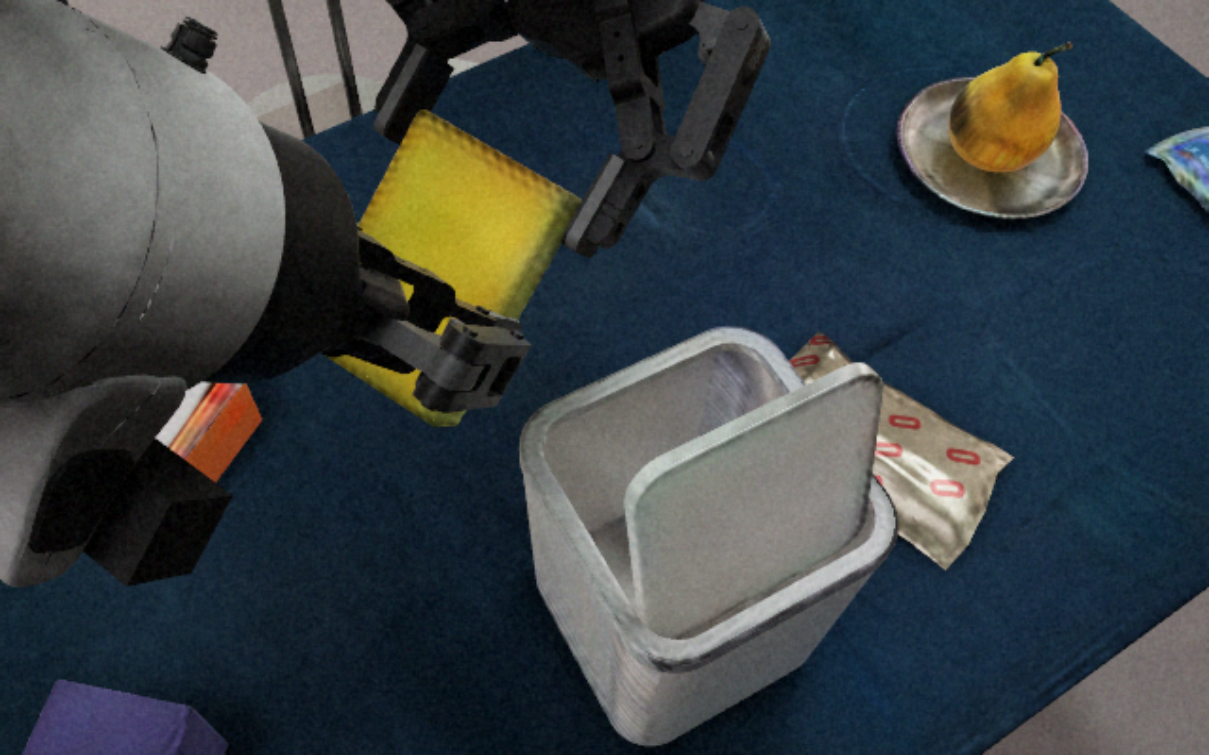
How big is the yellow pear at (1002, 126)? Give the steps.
Real size ≈ 8.2 cm
Opposite edges: (996, 171), (1013, 58)
Apparent size = √((1013 - 996)² + (171 - 58)²) = 114 px
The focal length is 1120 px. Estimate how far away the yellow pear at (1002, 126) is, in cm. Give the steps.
Depth = focal length × real size / apparent size = 1120 × 8.2 / 114 = 80.6 cm
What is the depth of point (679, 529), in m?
0.435
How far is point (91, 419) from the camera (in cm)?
24.8
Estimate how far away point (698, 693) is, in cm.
52.0
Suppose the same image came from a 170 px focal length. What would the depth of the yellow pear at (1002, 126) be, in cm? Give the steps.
Depth = focal length × real size / apparent size = 170 × 8.2 / 114 = 12.2 cm
